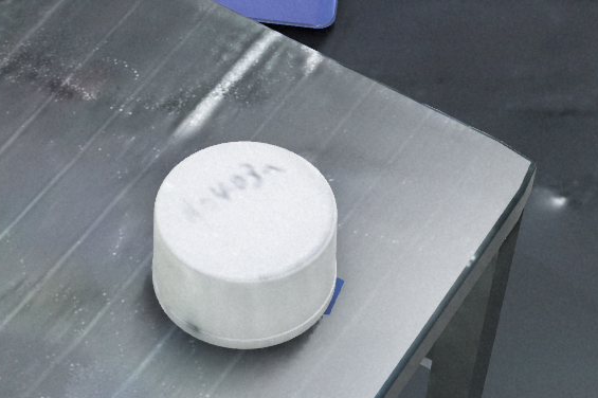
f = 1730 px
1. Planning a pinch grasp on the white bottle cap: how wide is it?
3.8 centimeters
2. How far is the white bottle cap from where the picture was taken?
36.3 centimeters
